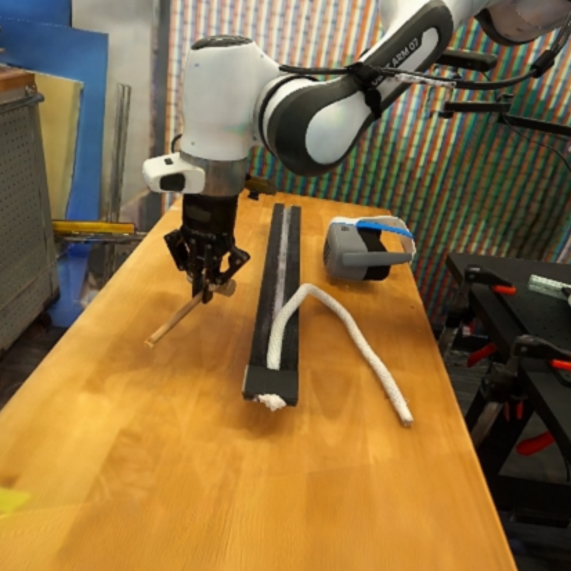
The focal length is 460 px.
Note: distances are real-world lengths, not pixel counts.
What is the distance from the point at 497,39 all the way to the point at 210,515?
0.75 metres

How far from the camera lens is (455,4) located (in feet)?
1.83

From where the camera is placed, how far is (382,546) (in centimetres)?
48.3

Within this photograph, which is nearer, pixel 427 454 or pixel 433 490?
pixel 433 490

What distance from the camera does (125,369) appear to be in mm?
643

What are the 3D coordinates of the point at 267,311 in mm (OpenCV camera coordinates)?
(-29, 41, 722)

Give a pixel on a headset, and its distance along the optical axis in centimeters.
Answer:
(353, 237), 93.0 centimeters

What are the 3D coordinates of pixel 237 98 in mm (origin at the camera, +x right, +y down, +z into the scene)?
(-56, -214, 524)

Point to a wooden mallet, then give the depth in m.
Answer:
(187, 307), 0.661 m

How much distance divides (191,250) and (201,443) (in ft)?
0.85

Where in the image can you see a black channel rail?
(286,386)

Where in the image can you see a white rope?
[274, 347]

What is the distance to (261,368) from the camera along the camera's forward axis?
23.89 inches

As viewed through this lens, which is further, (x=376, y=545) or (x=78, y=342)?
(x=78, y=342)

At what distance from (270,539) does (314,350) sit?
325 mm

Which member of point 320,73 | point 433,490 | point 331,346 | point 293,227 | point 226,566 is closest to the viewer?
point 226,566

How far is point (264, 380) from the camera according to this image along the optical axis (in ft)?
1.93

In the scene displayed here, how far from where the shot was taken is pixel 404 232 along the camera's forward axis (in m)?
0.96

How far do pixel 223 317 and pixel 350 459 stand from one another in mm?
327

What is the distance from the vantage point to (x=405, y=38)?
513mm

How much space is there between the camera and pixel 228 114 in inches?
20.78
